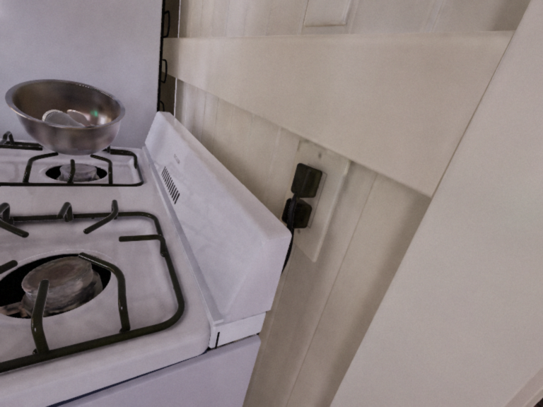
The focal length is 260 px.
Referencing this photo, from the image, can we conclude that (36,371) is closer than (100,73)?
Yes

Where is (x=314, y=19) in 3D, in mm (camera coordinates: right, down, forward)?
(48, -201, 287)

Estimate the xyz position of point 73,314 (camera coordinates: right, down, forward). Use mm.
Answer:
(-197, 110, 262)

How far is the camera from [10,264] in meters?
0.238

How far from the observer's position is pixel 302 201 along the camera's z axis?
0.302 m

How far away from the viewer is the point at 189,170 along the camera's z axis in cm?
40.8

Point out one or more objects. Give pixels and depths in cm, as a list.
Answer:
- plug [305,174]: 27.6 cm
- stove grate [15,363]: 19.2 cm
- small steel mixing bowl [20,97]: 47.4 cm

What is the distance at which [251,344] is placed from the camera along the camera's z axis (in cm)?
28.6

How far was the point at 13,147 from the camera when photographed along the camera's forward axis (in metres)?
0.475

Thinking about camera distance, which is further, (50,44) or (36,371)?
(50,44)

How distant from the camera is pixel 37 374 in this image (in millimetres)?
190

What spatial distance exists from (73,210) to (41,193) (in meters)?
0.076

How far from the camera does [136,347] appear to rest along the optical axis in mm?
224

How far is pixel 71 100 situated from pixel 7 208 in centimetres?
33.5

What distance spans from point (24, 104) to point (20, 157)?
13.2cm

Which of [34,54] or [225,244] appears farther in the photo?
[34,54]

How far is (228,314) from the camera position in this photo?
9.96 inches

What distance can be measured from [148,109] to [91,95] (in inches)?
7.46
